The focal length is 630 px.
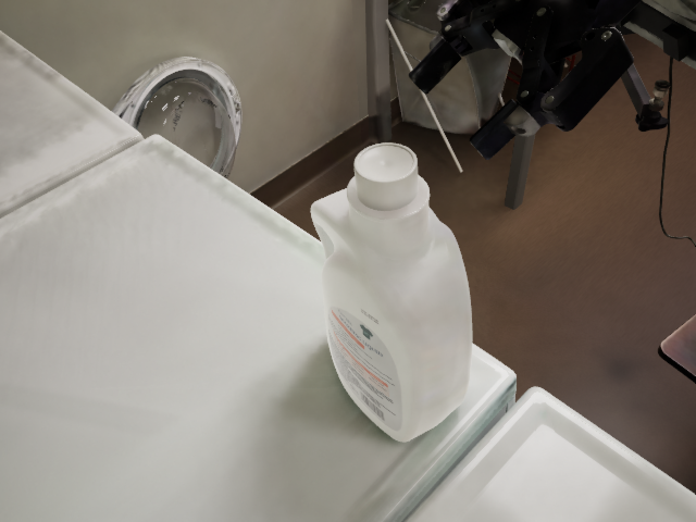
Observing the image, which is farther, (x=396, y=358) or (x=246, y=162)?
(x=246, y=162)

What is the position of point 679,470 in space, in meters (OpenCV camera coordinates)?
(0.907, 0.573, 1.713)

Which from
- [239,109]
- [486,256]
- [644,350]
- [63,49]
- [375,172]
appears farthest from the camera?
[486,256]

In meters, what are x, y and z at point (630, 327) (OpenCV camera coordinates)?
(0.923, 0.219, 2.047)

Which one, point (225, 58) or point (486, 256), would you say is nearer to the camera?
point (225, 58)

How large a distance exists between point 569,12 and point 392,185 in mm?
155

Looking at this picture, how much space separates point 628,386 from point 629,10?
1.733 metres

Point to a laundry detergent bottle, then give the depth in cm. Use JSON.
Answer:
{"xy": [402, 311], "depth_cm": 47.1}

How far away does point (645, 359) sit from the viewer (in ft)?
6.433

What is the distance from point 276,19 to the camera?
2138mm

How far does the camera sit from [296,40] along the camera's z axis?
88.58 inches

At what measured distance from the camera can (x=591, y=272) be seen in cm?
222.1

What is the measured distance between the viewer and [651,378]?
6.272ft

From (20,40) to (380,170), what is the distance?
1.497 m

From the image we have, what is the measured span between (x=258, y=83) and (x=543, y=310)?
1.266 m

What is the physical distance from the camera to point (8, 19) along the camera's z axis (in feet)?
5.026

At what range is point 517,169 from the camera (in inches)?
91.80

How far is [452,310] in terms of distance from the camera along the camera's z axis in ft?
1.603
